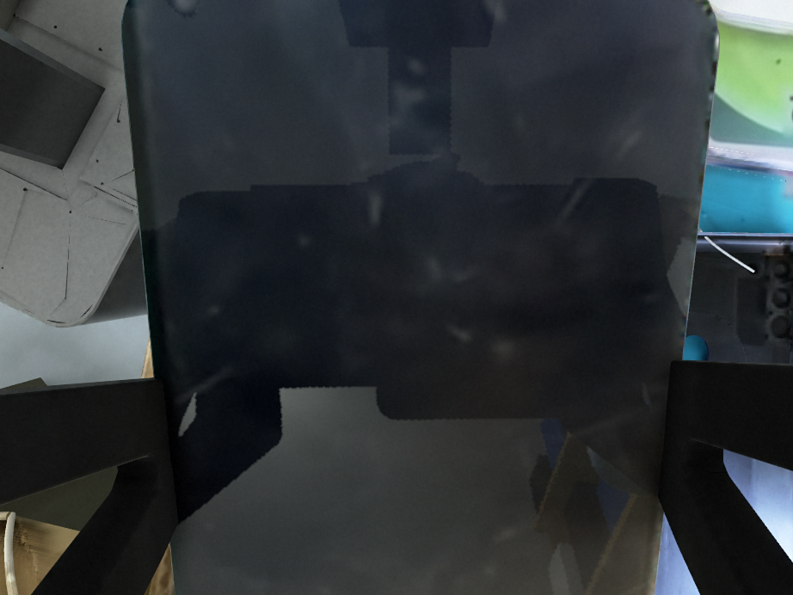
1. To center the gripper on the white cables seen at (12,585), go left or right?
left
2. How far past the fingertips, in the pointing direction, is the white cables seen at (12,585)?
133 mm
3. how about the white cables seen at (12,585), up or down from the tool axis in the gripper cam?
down
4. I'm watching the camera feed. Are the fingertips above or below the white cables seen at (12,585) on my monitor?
above
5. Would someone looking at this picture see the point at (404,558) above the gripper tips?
no
